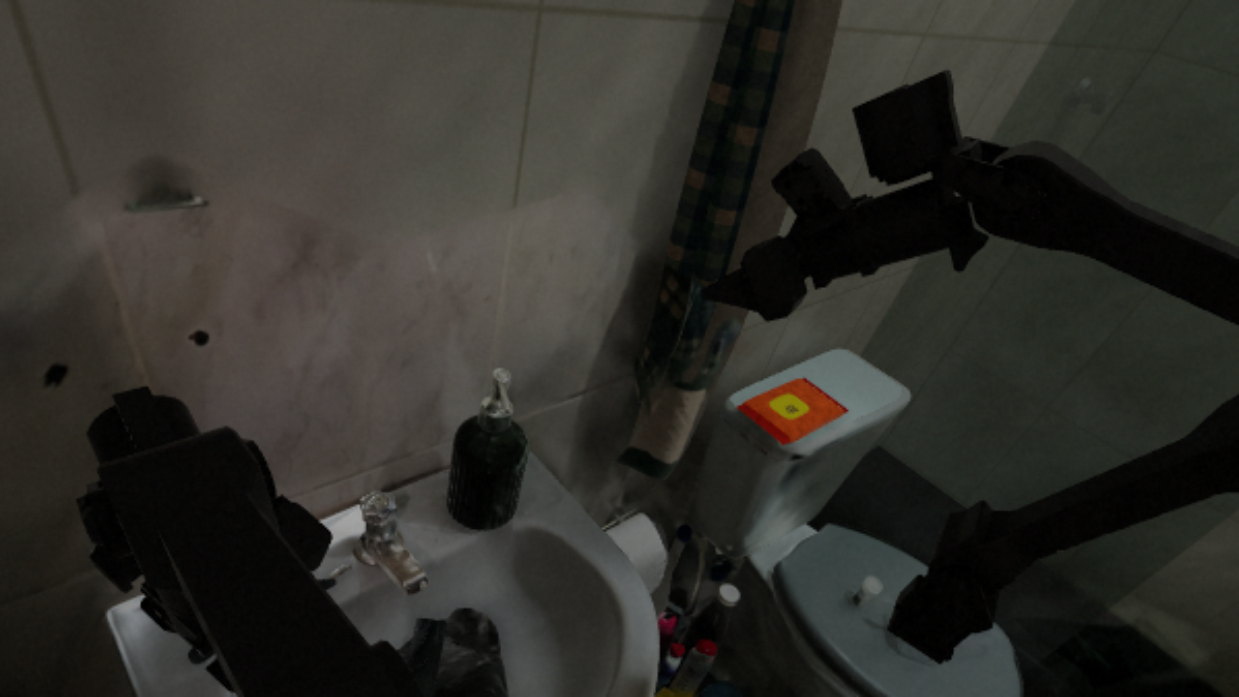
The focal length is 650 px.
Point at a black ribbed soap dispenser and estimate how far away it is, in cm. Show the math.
Pixel: (480, 495)
Opposite edges: (451, 470), (522, 478)
Size in pixels = √((522 − 451)² + (478 − 470)²) = 71 px
Actual size ≈ 7.2 cm
Distance = focal length × actual size / size in pixels = 650 × 7.2 / 71 = 65.9 cm
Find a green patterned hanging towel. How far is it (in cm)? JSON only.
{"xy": [749, 102], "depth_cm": 59.0}
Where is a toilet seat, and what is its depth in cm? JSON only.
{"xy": [832, 669], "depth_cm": 112.3}
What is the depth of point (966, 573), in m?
0.614
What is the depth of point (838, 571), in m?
1.243
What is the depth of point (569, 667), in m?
0.689
